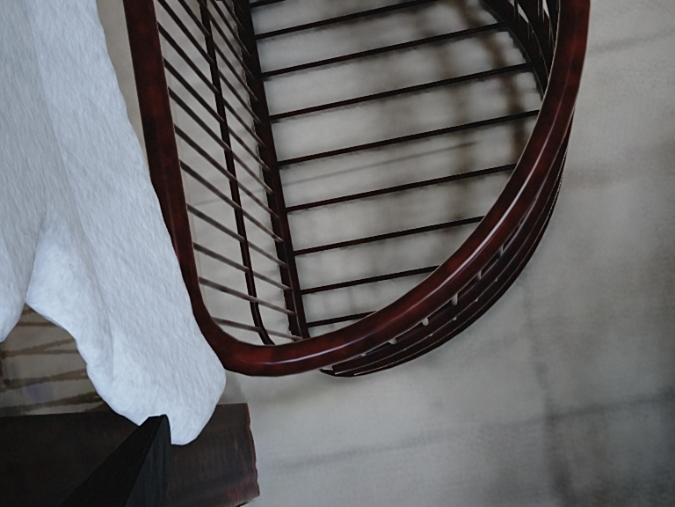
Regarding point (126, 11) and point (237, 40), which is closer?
point (126, 11)

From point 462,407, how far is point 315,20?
37.6 centimetres

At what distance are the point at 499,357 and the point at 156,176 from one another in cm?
45.1

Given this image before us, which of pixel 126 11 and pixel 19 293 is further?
pixel 126 11

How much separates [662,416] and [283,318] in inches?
13.19

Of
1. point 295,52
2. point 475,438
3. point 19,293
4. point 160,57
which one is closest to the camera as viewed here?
point 19,293

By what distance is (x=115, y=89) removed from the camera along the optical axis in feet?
1.39

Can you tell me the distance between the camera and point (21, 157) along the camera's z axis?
0.31 m

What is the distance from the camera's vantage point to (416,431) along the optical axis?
88.0cm

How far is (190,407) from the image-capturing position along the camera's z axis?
40.3 cm

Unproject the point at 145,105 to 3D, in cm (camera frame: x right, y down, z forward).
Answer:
(-9.6, -7.4, 51.5)

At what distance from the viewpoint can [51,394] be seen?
58.7 cm

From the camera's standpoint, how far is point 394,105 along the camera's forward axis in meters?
0.92

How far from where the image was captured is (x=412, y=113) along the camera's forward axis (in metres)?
0.92

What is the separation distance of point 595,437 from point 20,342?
497 mm

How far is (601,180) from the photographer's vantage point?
88.0 cm

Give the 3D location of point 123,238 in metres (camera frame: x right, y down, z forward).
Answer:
(-0.082, -0.006, 0.392)
